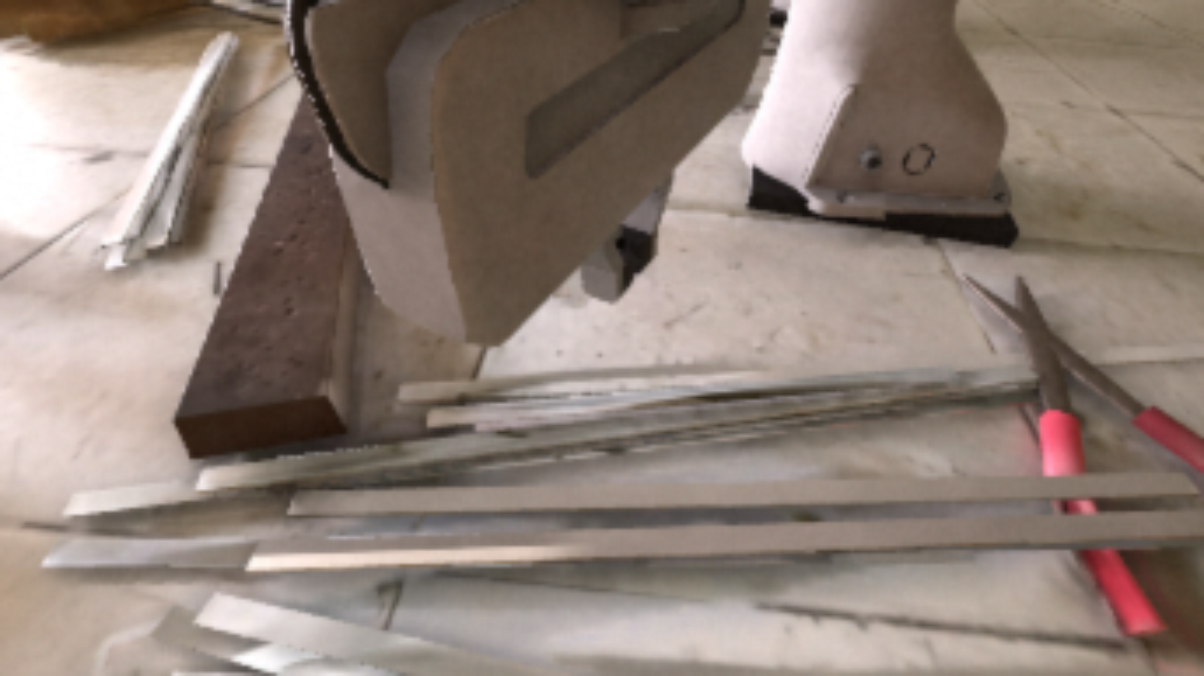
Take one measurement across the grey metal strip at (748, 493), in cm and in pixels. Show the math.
True span ≈ 41.5 cm
Endpoints: (291, 504), (1192, 483)
Span in the image = √((1192 − 291)² + (504 − 483)²) = 901 px
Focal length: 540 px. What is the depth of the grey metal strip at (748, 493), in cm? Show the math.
Distance from the camera = focal length × true span / span in the image = 540 × 41.5 / 901 = 24.9 cm
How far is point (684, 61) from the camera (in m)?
0.182
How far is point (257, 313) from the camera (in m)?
0.279
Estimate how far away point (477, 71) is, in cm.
10.3
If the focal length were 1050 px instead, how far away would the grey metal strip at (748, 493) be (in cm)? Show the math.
Distance from the camera = focal length × true span / span in the image = 1050 × 41.5 / 901 = 48.4 cm
